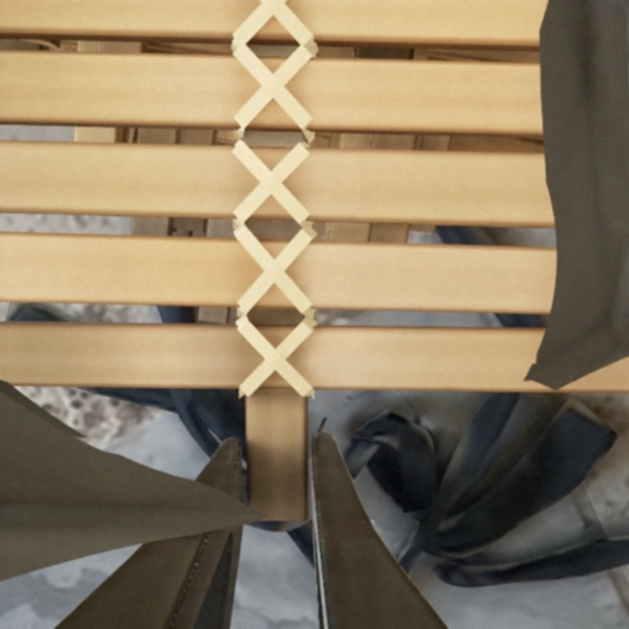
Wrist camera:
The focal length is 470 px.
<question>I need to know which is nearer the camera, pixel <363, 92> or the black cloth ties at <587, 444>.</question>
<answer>The closer one is pixel <363, 92>.</answer>
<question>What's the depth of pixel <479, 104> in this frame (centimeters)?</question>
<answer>9.3 centimeters or so.</answer>
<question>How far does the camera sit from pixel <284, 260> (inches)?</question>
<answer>3.8 inches from the camera.</answer>
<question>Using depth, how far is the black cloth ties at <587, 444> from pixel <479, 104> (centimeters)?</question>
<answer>Roughly 18.7 centimeters in a straight line.</answer>
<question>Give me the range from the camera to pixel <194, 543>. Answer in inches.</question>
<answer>Approximately 2.7 inches.</answer>
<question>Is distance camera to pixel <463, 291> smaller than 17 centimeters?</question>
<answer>yes</answer>
